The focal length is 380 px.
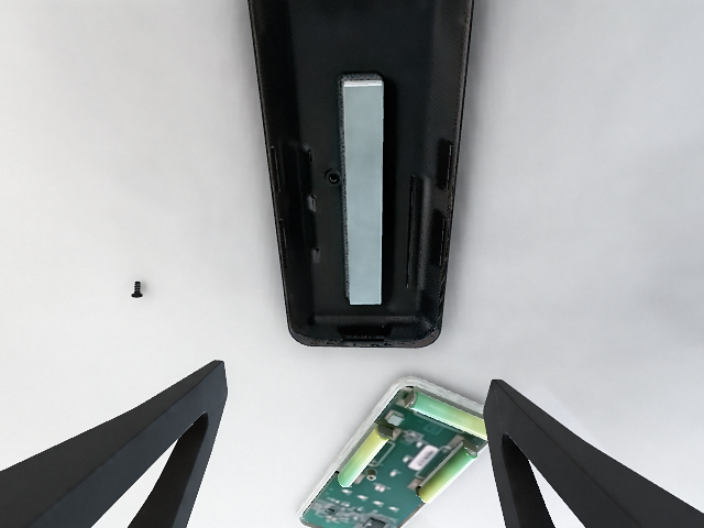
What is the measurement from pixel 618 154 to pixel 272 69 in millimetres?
111

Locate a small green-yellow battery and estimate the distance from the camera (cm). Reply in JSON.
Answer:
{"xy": [448, 475], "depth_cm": 18.2}

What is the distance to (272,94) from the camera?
0.373 feet

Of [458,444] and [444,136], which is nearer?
[444,136]

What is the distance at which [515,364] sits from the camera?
0.531 feet

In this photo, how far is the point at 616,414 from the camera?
0.563 ft

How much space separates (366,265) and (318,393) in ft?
0.238

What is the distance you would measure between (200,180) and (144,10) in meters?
0.050

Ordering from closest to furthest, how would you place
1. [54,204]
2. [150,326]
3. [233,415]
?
[54,204], [150,326], [233,415]

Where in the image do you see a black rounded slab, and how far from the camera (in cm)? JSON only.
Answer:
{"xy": [376, 127], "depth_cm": 11.7}

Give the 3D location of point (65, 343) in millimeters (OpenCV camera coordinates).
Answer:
(-128, 36, 170)

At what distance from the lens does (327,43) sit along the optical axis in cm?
11.0

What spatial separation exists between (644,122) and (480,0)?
6.2 centimetres

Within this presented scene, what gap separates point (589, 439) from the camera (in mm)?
180

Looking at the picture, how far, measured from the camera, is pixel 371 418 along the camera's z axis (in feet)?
0.580

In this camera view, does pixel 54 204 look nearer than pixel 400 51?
No

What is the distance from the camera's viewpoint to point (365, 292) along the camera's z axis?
143 mm

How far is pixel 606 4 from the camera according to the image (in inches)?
4.11

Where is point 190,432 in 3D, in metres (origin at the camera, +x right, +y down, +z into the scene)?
(-0.043, 0.045, 0.101)
